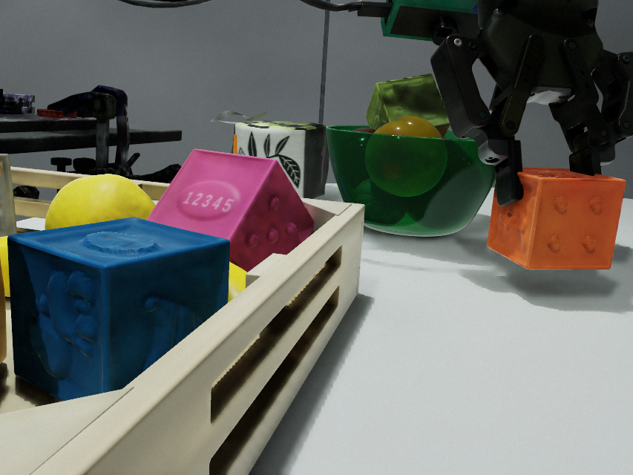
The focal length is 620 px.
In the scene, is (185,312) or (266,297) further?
(185,312)

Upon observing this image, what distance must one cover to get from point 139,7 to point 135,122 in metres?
0.317

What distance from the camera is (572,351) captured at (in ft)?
0.966

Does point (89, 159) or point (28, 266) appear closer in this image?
point (28, 266)

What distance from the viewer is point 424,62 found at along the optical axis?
5.333 feet

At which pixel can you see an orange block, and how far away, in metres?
(565,206), 0.353 metres

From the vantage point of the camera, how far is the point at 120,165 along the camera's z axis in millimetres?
765

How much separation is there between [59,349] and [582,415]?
0.189m

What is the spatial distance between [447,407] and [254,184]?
0.132 m

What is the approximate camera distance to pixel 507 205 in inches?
15.28

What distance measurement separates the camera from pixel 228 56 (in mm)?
1714

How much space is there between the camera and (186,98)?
1759mm

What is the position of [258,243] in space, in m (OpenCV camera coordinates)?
(-0.028, 0.003, 0.297)

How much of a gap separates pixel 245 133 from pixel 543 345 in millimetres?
384

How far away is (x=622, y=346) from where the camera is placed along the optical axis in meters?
0.305

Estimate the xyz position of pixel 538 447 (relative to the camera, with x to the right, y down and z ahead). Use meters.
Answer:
(0.075, 0.071, 0.210)

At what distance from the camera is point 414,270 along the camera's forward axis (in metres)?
0.416

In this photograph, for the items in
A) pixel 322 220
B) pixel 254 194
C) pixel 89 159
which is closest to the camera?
pixel 254 194
